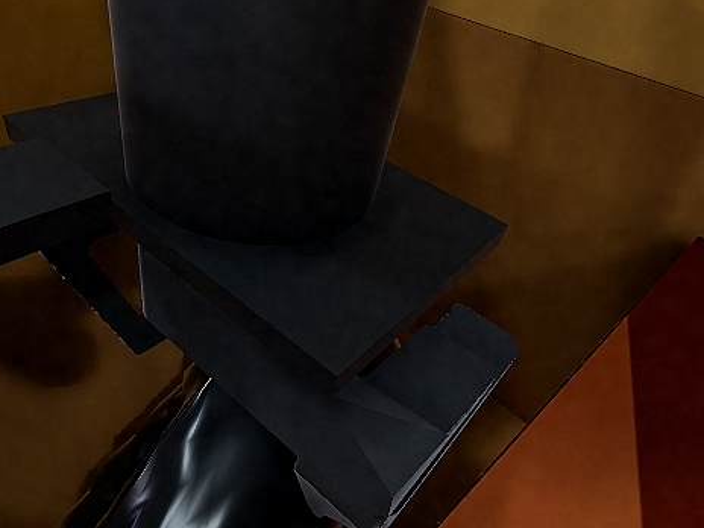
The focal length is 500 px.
The depth of point [137, 126] is 3 inches.
The distance from the camera to point [279, 155] is 3 inches.
Point [575, 222] has a depth from the camera of 8 inches.
The 3D distance between point [140, 119] and point [480, 47] comes to 6 inches.
The distance from the camera to point [140, 119] is 3 inches.
Of point [232, 117] and point [480, 47], the one nearer the lens is point [232, 117].
The segment joining point [575, 222] and point [235, 25] has a length of 7 inches.
The distance between the lens and point [235, 25] is 3 inches.
